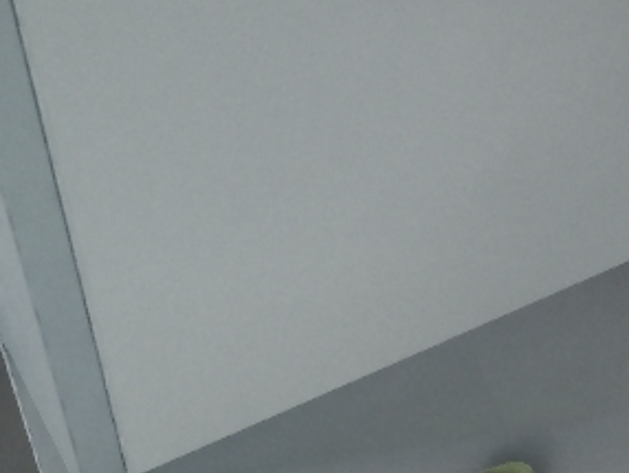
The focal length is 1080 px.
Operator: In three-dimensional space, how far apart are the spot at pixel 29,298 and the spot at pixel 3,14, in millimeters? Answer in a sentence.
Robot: That's roughly 90 millimeters.
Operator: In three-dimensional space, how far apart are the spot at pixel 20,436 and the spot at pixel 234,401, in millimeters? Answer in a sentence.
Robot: That's roughly 1160 millimeters.
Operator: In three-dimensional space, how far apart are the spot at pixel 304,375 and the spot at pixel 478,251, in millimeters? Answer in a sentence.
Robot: That's roughly 82 millimeters.
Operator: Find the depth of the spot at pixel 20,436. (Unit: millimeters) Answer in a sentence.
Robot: That's 1471 millimeters.
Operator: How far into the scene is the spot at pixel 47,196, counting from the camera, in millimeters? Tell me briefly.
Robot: Looks like 312 millimeters.
